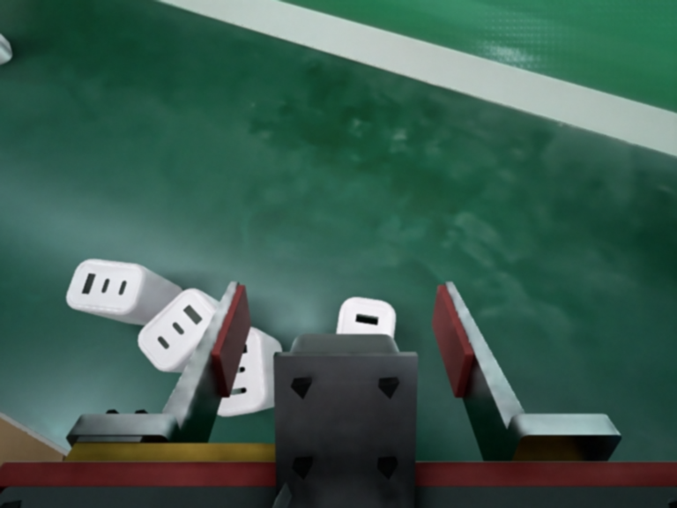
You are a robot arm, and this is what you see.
left or right from the fingertips to the spot at pixel (664, 23):
right
left or right from the fingertips to the spot at pixel (600, 14):
right
Up/down to aim the gripper at the spot at pixel (668, 94) (camera frame):
up
tool-frame up/down offset to the spot at pixel (664, 23):
up by 0.113 metres
L/R offset from the gripper to the spot at pixel (668, 94):
right by 0.262 metres
the spot at pixel (668, 94) along-axis offset from fingertips:
0.187 metres
Up/down (gripper camera) from the gripper's centerline to the spot at pixel (600, 14):
up
